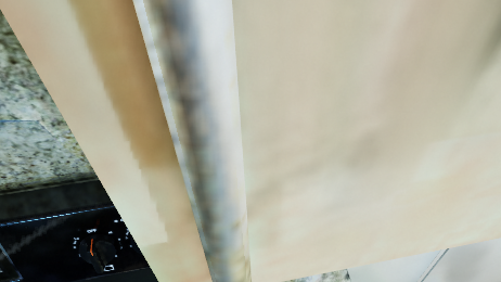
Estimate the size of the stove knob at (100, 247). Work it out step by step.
True size ≈ 5.1 cm
Edges: (86, 261), (111, 237)
Size in pixels = √((111 - 86)² + (261 - 237)²) = 35 px
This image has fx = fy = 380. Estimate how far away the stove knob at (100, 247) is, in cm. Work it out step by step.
Depth = focal length × true size / size in pixels = 380 × 5.1 / 35 = 55.4 cm
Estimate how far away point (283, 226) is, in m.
0.164
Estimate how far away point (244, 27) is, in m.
0.088
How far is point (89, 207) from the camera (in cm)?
51.2
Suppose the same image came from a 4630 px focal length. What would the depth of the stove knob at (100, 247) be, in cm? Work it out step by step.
Depth = focal length × true size / size in pixels = 4630 × 5.1 / 35 = 674.7 cm
